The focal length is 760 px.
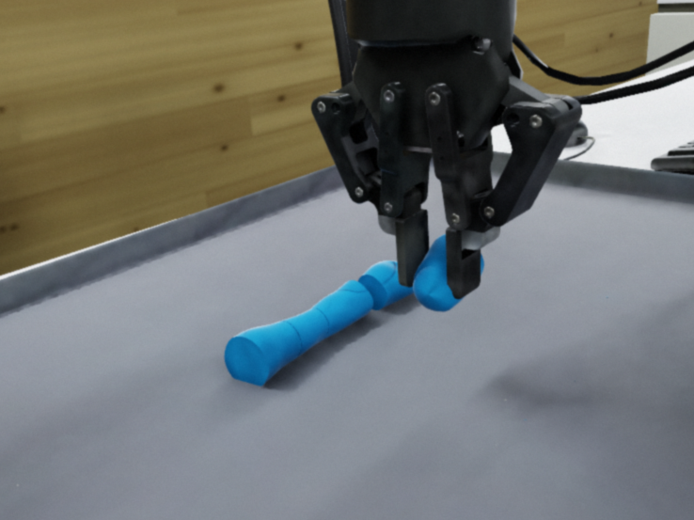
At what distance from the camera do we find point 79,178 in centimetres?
211.7

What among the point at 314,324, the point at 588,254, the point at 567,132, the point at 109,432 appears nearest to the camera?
the point at 567,132

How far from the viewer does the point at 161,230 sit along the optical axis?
0.645 meters

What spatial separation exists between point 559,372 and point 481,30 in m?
0.197

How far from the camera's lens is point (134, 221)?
2273 mm

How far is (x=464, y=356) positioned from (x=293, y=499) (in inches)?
6.02

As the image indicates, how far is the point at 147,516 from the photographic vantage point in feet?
1.081

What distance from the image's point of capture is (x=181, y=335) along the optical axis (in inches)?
19.54

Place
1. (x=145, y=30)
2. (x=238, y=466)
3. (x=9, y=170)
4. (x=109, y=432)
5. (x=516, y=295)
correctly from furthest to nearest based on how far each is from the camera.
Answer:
(x=145, y=30)
(x=9, y=170)
(x=516, y=295)
(x=109, y=432)
(x=238, y=466)

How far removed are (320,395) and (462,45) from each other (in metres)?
0.197

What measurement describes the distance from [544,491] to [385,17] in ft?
0.700

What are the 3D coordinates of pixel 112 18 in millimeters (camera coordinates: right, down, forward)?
(-651, -670, 2089)

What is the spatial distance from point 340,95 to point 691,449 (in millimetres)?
235

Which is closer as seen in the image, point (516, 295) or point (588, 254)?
point (516, 295)

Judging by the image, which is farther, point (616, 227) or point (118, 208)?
point (118, 208)

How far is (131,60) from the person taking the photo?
2.155 m

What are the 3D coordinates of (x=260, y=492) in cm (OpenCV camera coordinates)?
(-3.9, 10.6, 34.1)

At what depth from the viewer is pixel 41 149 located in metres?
2.023

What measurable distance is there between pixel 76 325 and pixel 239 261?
14.6 centimetres

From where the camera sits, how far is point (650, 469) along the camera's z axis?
34.3 cm

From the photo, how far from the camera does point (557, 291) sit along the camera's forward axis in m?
0.523

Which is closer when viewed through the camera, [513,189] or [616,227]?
[513,189]

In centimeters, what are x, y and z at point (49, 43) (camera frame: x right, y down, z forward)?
(-78.7, -57.2, 197.9)
